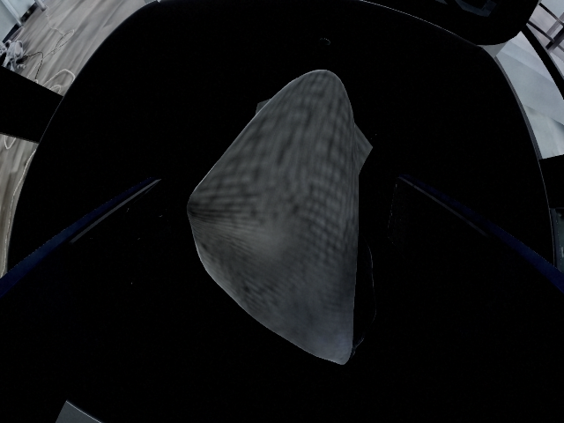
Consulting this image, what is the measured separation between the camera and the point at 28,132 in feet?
0.477

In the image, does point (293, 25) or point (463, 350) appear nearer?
point (463, 350)

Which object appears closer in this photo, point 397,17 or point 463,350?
point 463,350

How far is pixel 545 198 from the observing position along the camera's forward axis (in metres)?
0.133

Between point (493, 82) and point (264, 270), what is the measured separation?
0.302 m

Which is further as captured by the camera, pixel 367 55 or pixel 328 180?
pixel 367 55

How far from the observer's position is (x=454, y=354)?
12.4 centimetres

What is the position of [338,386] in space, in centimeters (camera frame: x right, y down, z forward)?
(3.6, 11.1, 12.7)

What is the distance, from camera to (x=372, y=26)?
0.630ft

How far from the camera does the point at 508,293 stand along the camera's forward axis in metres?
0.033

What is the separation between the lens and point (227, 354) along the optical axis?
0.433 feet

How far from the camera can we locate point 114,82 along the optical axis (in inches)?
6.33

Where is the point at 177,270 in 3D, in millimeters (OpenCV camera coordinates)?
(-64, 36, 140)

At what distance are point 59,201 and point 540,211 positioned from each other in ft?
1.277

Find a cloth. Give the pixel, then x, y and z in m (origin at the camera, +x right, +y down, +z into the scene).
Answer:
[303,285], at (0.007, 0.024, 0.079)

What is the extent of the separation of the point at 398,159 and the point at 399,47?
132mm

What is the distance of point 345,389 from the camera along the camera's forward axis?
126mm

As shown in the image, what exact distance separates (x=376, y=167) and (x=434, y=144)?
2.23 inches
